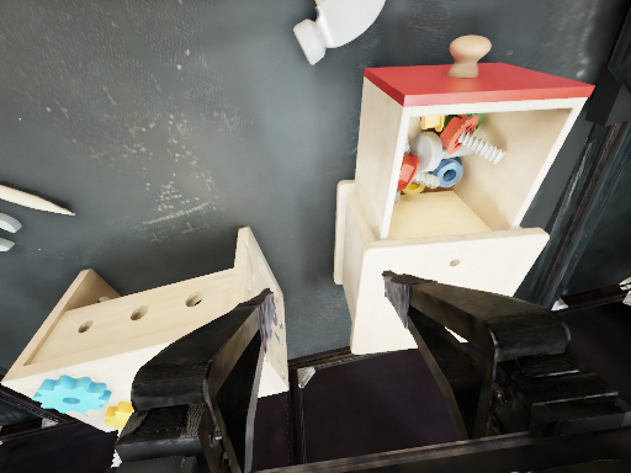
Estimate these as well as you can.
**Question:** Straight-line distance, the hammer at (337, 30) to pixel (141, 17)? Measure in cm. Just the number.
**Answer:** 13.7

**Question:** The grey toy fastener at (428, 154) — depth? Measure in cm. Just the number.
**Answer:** 24.2

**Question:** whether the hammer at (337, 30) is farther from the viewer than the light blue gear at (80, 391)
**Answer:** no

